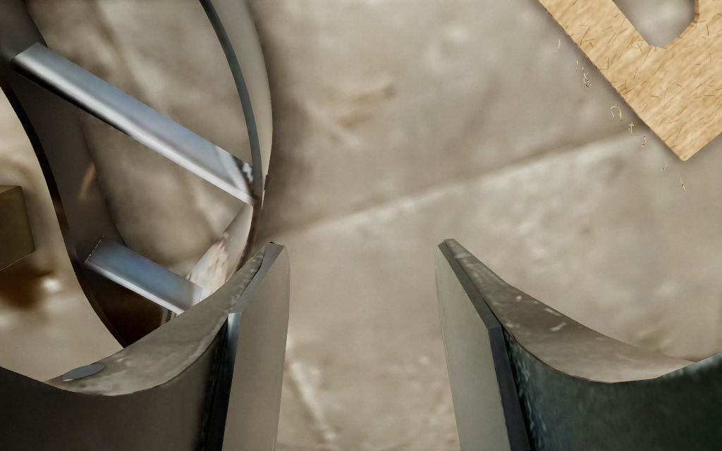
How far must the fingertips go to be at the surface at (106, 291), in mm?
102
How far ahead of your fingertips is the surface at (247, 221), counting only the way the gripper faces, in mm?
33
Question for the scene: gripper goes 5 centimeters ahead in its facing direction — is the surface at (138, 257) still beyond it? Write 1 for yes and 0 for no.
0
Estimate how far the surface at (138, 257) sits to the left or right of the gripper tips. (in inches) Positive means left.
2.9
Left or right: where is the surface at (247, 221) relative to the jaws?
left
